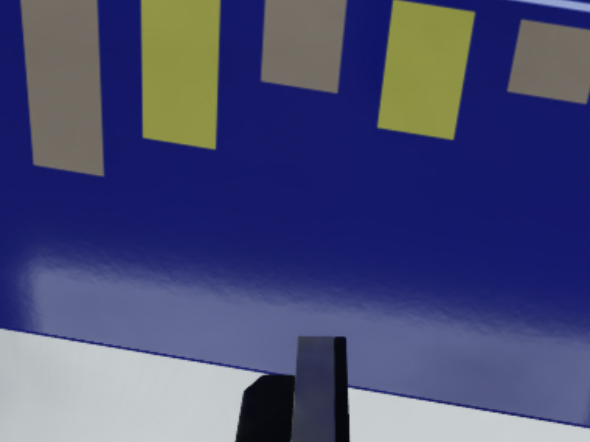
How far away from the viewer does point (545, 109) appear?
0.18 meters

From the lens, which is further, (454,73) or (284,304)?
(284,304)

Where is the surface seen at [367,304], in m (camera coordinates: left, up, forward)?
(-0.013, -0.015, 0.209)

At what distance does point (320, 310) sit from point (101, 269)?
0.04 metres

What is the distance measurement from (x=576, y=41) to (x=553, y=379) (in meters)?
0.07

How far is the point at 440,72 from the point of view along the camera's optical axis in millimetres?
181

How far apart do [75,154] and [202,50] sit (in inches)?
1.24

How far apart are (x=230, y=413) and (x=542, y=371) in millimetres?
155

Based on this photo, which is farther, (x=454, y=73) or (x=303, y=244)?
(x=303, y=244)

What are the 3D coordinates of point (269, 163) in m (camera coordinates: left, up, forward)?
(0.004, 0.009, 0.196)

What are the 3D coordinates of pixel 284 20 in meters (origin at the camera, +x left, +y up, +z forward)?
(0.001, 0.030, 0.181)

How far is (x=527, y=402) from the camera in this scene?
216 mm

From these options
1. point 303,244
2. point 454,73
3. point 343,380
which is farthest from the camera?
point 303,244

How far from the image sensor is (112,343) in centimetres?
22.6

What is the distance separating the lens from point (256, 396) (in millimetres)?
151

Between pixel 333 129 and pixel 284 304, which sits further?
pixel 284 304

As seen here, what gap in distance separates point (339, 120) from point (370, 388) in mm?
57

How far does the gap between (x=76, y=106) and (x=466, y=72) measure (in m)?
0.06

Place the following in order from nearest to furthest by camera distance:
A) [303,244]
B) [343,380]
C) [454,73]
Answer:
[343,380], [454,73], [303,244]

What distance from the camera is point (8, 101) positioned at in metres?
0.20

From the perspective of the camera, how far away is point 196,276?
0.21 m

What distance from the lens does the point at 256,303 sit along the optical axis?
0.21 metres

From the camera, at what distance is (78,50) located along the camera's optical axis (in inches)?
7.50
